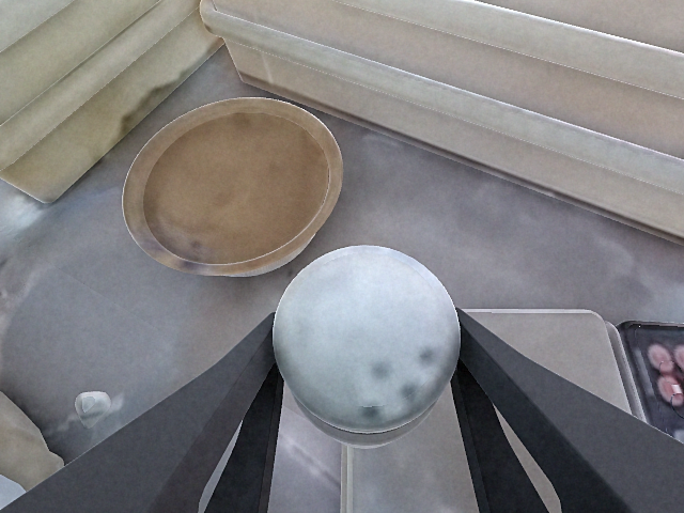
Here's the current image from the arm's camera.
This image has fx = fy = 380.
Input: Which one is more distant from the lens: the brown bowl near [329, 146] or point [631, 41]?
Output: the brown bowl near [329, 146]
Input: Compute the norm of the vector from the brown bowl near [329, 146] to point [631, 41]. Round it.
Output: 0.18 m
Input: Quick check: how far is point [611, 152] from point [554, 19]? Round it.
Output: 0.09 m
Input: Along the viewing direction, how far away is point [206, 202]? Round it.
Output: 0.28 m
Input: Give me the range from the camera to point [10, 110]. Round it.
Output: 0.27 m
